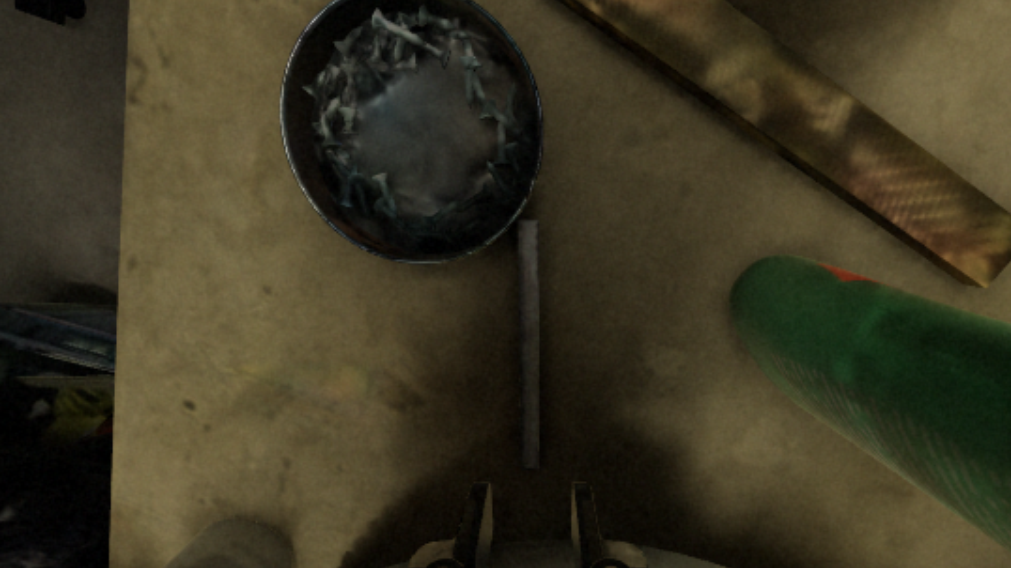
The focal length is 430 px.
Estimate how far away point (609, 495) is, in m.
0.220
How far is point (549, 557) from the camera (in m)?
0.156
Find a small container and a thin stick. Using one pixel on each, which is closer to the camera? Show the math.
Small container: at (410, 147), depth ~ 15.8 cm
Thin stick: at (532, 463), depth ~ 20.7 cm
Depths: 15.8 < 20.7
Answer: small container
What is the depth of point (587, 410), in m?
0.207
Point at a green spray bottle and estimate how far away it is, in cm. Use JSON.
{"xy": [987, 424], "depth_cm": 8.7}
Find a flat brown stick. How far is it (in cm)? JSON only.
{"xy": [848, 160], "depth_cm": 16.5}
